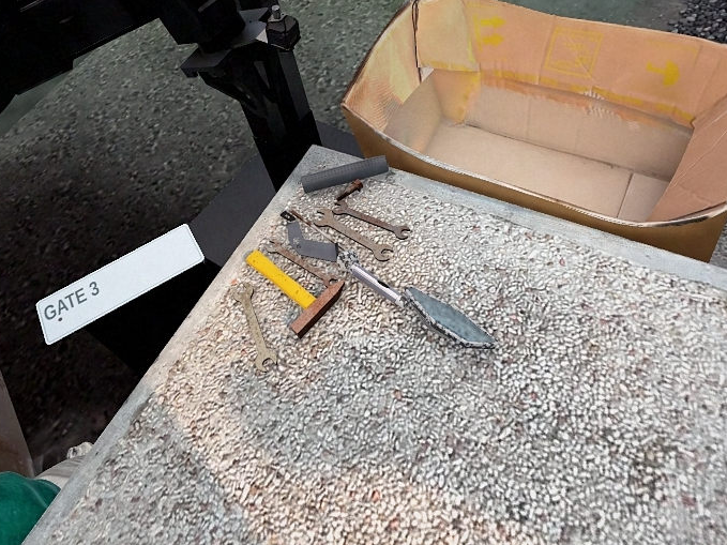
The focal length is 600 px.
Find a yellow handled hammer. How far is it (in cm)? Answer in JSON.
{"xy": [333, 293], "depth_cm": 76.2}
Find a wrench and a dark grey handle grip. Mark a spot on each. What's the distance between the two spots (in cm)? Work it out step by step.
Wrench: pixel (248, 293), depth: about 79.6 cm
Dark grey handle grip: pixel (351, 169), depth: about 86.6 cm
Gap in the image plane: about 22.1 cm
Depth gap = 86.6 - 79.6 = 7.0 cm
Straight-line distance = sqrt(gap in the image plane^2 + depth gap^2) = sqrt(22.1^2 + 7.0^2) = 23.2 cm
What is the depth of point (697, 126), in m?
0.947
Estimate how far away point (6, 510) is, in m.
0.783
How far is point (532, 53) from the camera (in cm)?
104.0
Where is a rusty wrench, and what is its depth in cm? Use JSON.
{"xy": [374, 246], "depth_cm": 80.9}
